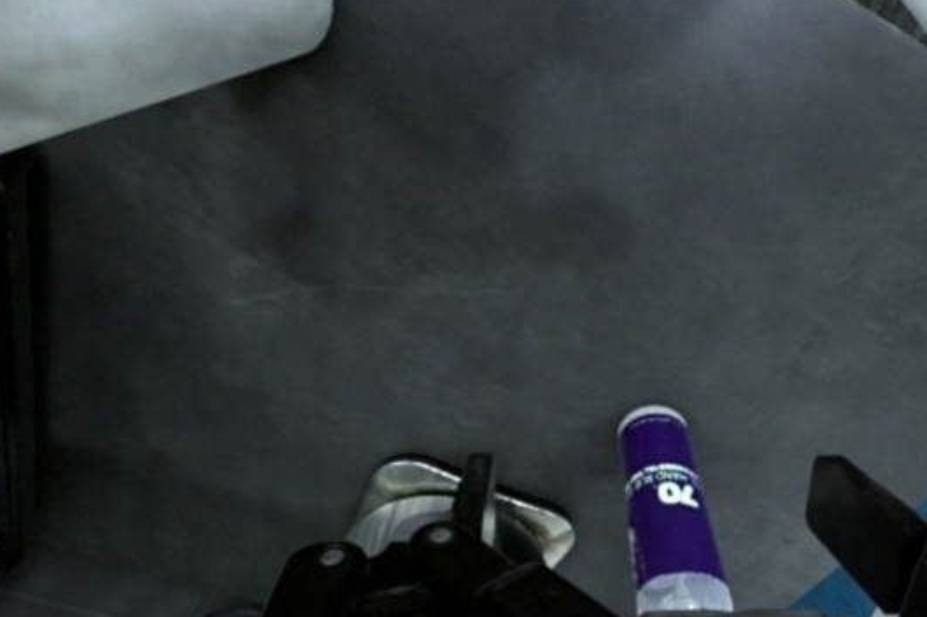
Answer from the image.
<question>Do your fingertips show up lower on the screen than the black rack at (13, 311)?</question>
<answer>yes</answer>
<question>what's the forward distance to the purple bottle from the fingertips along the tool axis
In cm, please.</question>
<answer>10.8</answer>
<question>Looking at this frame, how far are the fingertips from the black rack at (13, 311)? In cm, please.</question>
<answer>35.2</answer>
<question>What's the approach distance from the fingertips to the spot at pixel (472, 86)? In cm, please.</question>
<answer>15.6</answer>
